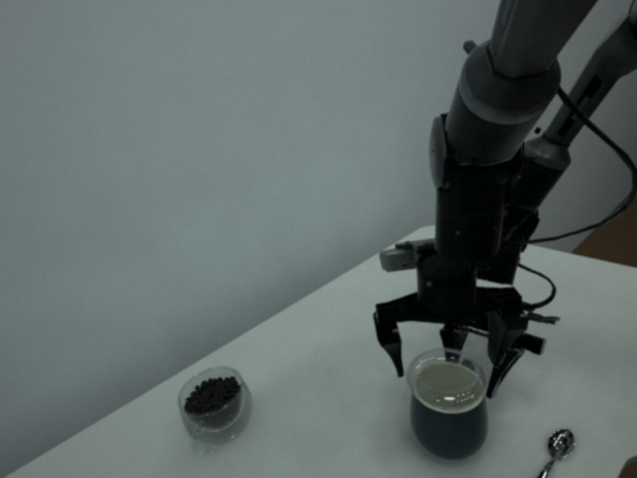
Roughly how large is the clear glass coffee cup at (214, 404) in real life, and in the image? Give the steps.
Actual size: about 11.0 cm
Opposite edges: (203, 370), (228, 445)
Apparent size = sqrt((228 - 203)^2 + (445 - 370)^2) = 79 px
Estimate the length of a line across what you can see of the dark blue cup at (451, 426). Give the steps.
Actual size: about 8.8 cm
Opposite edges: (410, 426), (488, 427)
Apparent size = sqrt((488 - 410)^2 + (427 - 426)^2) = 78 px
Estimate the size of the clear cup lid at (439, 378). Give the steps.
Actual size: about 9.1 cm
Opposite edges: (405, 378), (488, 378)
Apparent size = 488 - 405 = 83 px
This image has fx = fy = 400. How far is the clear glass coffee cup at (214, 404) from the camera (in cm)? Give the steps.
Depth = focal length * actual size / apparent size = 400 * 11.0 / 79 = 55.7 cm
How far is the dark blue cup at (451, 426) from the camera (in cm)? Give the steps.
Depth = focal length * actual size / apparent size = 400 * 8.8 / 78 = 45.1 cm
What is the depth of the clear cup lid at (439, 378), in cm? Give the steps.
Depth = focal length * actual size / apparent size = 400 * 9.1 / 83 = 43.9 cm
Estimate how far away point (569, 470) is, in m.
0.45
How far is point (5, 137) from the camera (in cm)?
51.2
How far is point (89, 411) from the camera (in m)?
0.68
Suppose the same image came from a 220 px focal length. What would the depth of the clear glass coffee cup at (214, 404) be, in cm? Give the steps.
Depth = focal length * actual size / apparent size = 220 * 11.0 / 79 = 30.6 cm
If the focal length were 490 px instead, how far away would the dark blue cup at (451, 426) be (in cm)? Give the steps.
Depth = focal length * actual size / apparent size = 490 * 8.8 / 78 = 55.3 cm
